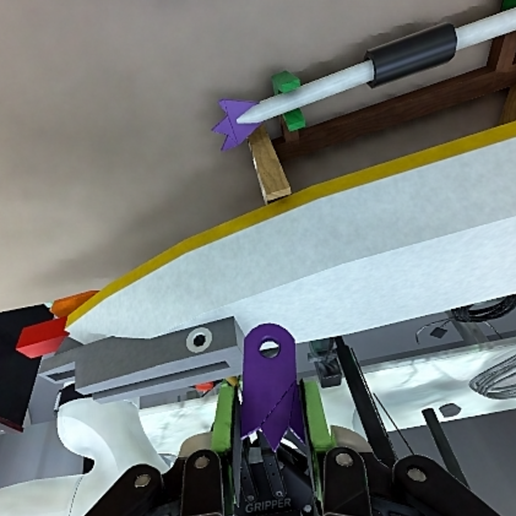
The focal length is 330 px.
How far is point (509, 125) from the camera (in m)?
0.21
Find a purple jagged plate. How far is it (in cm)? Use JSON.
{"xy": [278, 384], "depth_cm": 14.7}
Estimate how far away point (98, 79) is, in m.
0.24
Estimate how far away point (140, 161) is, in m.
0.30
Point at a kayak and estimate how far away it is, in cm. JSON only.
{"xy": [289, 259], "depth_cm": 21.9}
